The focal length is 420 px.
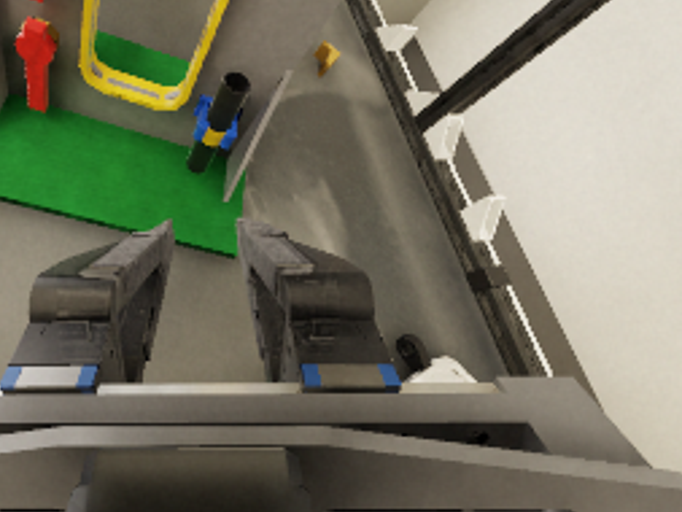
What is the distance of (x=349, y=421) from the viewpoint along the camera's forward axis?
8.4cm

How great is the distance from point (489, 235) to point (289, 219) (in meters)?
0.188

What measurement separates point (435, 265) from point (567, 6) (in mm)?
210

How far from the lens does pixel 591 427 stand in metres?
0.097

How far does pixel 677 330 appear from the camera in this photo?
1418 millimetres

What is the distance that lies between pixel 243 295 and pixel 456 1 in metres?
1.808

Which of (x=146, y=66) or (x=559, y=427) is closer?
(x=559, y=427)

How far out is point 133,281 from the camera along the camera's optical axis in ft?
0.329

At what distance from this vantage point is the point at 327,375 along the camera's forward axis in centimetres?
9.0

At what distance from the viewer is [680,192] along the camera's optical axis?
137.0 centimetres

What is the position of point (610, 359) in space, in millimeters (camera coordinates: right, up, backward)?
(671, -268, -1535)

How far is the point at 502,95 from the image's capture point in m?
1.650

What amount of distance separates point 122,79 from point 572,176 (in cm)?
151.1

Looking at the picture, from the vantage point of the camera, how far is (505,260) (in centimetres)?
171.1

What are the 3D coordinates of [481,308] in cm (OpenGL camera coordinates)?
(10.0, -4.0, -42.5)

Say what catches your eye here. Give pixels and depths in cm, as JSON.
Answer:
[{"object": "black tube", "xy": [225, 101], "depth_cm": 23.0}, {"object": "red turning handle", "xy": [31, 47], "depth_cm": 18.0}]
